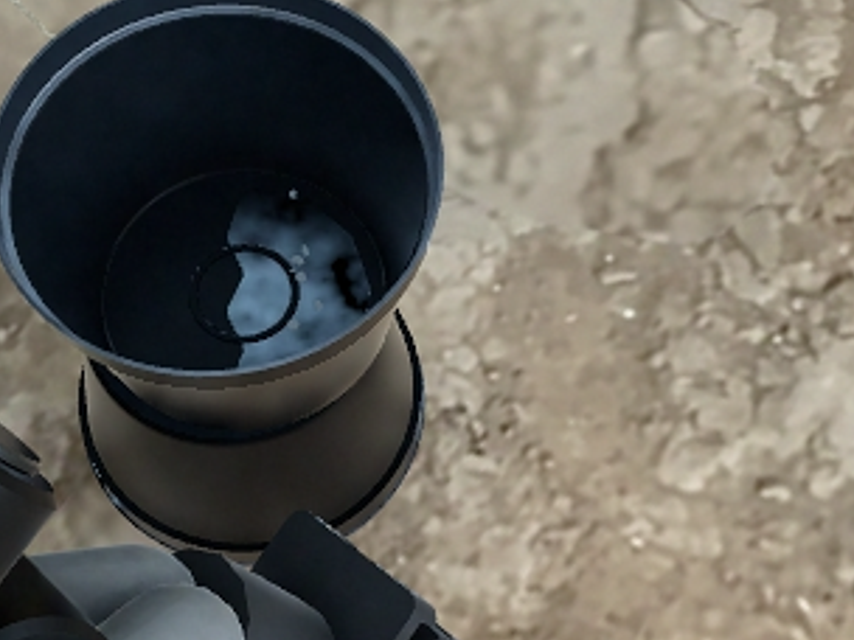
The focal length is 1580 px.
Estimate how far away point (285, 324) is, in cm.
58.1
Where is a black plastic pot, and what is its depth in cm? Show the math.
Pixel: (167, 225)
Edge pixels: (11, 88), (407, 286)
Size in pixels = sqrt((407 - 11)^2 + (286 - 88)^2) = 443 px
True size ≈ 15.4 cm
Depth = focal length * true size / size in pixels = 1580 * 15.4 / 443 = 54.9 cm
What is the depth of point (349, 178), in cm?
59.0
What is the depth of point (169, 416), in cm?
56.9
